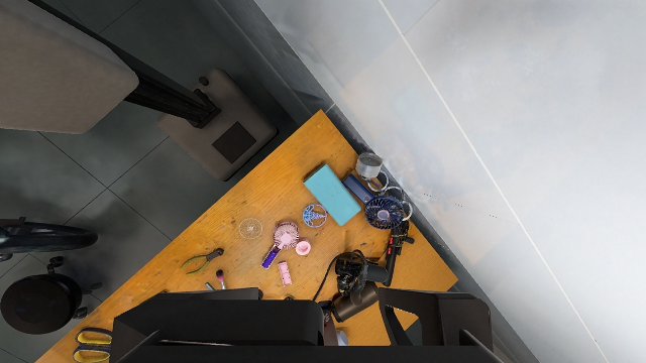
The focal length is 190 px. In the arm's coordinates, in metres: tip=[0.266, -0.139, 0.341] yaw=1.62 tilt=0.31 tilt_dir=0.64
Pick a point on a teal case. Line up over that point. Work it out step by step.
Teal case: at (335, 204)
Where the gripper would land: (296, 189)
Error right in the picture ≈ 0.106 m
Error up in the picture ≈ -0.039 m
Picture right, in the arm's axes = (cos(yaw), sin(yaw)) = (cos(1.62), sin(1.62)) = (-0.049, 0.999)
Picture up, in the arm's axes = (-sin(yaw), cos(yaw)) = (-0.999, -0.049)
Move = error right * picture right + error up * picture up = 0.106 * (-0.049, 0.999) + (-0.039) * (-0.999, -0.049) = (0.034, 0.108) m
Goal = tip + move = (0.266, -0.139) + (0.034, 0.108) = (0.300, -0.031) m
Distance to move = sqrt(0.034^2 + 0.108^2) = 0.113 m
Lined up before the move (within 0.02 m)? 0.113 >= 0.02, so no
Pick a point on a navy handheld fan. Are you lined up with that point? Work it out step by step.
Navy handheld fan: at (375, 213)
Where the gripper would land: (296, 189)
Error right in the picture ≈ 0.226 m
Error up in the picture ≈ -0.071 m
Picture right, in the arm's axes = (cos(yaw), sin(yaw)) = (cos(1.62), sin(1.62)) = (-0.049, 0.999)
Picture up, in the arm's axes = (-sin(yaw), cos(yaw)) = (-0.999, -0.049)
Move = error right * picture right + error up * picture up = 0.226 * (-0.049, 0.999) + (-0.071) * (-0.999, -0.049) = (0.060, 0.229) m
Goal = tip + move = (0.266, -0.139) + (0.060, 0.229) = (0.326, 0.090) m
Distance to move = sqrt(0.060^2 + 0.229^2) = 0.237 m
Lined up (within 0.02 m)? 0.237 >= 0.02, so no
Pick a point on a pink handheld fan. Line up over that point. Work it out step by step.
Pink handheld fan: at (287, 235)
Where the gripper would land: (296, 189)
Error right in the picture ≈ -0.028 m
Error up in the picture ≈ -0.115 m
Picture right, in the arm's axes = (cos(yaw), sin(yaw)) = (cos(1.62), sin(1.62)) = (-0.049, 0.999)
Picture up, in the arm's axes = (-sin(yaw), cos(yaw)) = (-0.999, -0.049)
Move = error right * picture right + error up * picture up = -0.028 * (-0.049, 0.999) + (-0.115) * (-0.999, -0.049) = (0.116, -0.022) m
Goal = tip + move = (0.266, -0.139) + (0.116, -0.022) = (0.382, -0.161) m
Distance to move = sqrt(0.116^2 + (-0.022)^2) = 0.118 m
Lined up before the move (within 0.02 m)? 0.118 >= 0.02, so no
